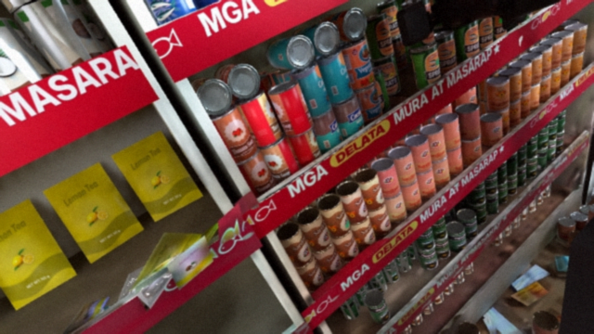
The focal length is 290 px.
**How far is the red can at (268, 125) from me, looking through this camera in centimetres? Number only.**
48.6

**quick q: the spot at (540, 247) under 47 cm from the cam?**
no

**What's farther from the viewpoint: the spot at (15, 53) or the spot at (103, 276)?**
spot at (103, 276)

